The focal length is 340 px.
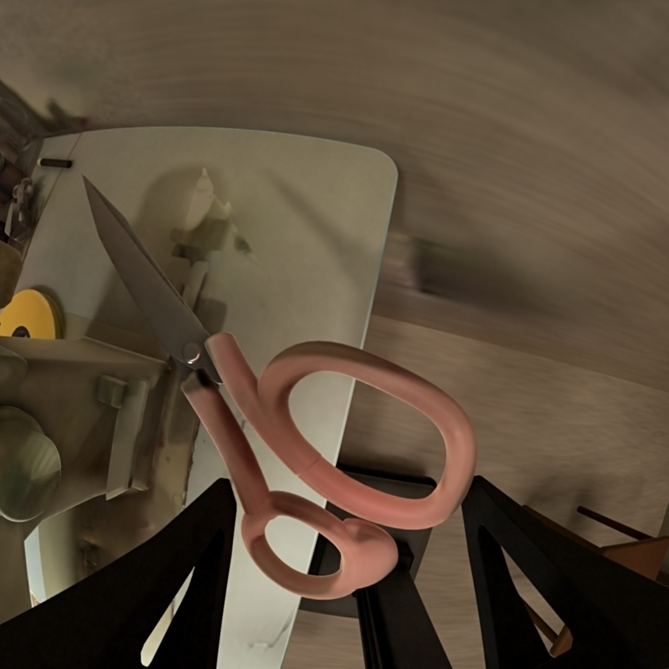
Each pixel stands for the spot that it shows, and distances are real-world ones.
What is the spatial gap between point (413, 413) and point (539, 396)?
0.480 metres

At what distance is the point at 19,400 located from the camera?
0.371 feet

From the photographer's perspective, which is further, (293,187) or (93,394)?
(293,187)

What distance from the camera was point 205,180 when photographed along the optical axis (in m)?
0.281

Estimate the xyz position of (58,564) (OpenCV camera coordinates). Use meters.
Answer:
(-0.305, 0.254, 0.223)

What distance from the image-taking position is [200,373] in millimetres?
91

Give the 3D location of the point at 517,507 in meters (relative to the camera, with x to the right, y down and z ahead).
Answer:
(0.045, 0.043, 0.068)

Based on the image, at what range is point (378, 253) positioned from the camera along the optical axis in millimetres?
272

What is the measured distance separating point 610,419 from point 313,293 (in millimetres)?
1421

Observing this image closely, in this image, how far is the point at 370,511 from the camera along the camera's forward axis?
0.264ft

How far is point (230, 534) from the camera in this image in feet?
0.277

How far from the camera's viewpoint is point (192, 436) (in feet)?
0.817

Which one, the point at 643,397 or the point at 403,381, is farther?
the point at 643,397

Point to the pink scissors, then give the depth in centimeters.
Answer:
(183, 333), 9.5 centimeters

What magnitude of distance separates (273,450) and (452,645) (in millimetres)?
1545

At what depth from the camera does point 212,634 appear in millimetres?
61

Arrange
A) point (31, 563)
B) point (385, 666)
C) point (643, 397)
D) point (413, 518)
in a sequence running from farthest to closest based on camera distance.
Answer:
point (643, 397) → point (385, 666) → point (31, 563) → point (413, 518)

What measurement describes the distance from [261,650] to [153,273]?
347 millimetres
